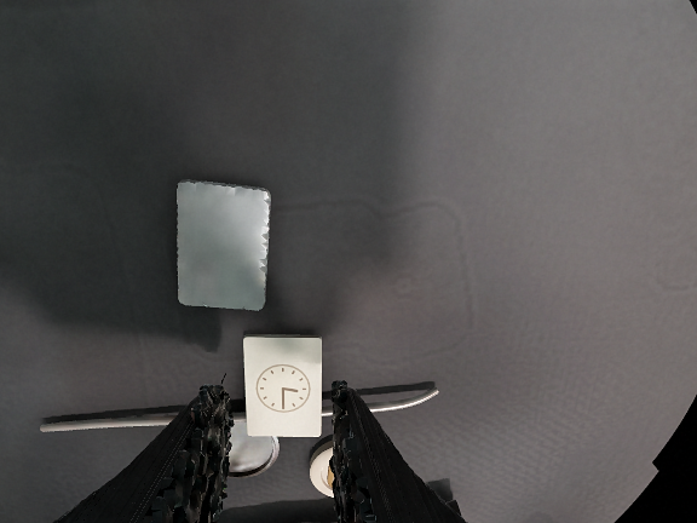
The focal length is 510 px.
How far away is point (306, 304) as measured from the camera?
4.70 inches

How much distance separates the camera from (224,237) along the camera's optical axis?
0.351ft

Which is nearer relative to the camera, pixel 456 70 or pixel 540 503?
pixel 456 70

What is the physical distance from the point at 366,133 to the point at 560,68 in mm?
39

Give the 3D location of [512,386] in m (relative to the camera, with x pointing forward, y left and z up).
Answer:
(0.136, -0.042, -0.033)

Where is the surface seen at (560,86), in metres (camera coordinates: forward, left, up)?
(0.102, -0.041, 0.034)

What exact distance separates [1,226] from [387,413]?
10.4cm

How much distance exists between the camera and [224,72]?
0.094 metres

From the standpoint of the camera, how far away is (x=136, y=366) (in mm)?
124

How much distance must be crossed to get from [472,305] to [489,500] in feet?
0.231

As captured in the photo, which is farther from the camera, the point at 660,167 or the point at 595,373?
the point at 595,373

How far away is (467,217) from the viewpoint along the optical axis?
0.369 feet

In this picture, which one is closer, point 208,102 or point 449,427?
point 208,102

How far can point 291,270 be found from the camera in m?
0.115

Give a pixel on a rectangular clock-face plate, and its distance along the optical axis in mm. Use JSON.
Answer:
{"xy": [294, 381], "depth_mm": 124}

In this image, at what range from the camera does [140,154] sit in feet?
0.328

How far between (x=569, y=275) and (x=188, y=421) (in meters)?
0.090

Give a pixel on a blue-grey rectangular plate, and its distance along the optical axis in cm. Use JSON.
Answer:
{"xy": [238, 271], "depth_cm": 11.1}

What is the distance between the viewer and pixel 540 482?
0.154 m

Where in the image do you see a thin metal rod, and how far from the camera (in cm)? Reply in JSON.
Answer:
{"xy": [96, 424], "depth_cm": 12.7}
